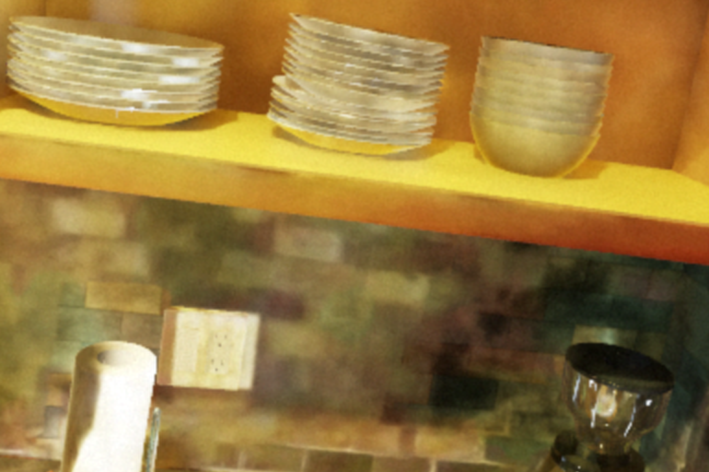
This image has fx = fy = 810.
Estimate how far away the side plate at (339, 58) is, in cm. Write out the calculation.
Physical span: about 16.3 cm
Edges: (293, 46), (437, 73)
Span in the image = sqrt((437 - 293)^2 + (73 - 46)^2) = 147 px
Distance = focal length * physical span / span in the image = 810 * 16.3 / 147 = 89.8 cm
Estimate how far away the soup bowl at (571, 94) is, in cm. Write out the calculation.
Physical span: about 14.8 cm
Edges: (475, 81), (604, 101)
Span in the image = sqrt((604 - 475)^2 + (101 - 81)^2) = 131 px
Distance = focal length * physical span / span in the image = 810 * 14.8 / 131 = 91.5 cm
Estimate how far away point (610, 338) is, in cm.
121.9
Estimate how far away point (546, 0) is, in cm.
109.2
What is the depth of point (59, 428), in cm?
114.4
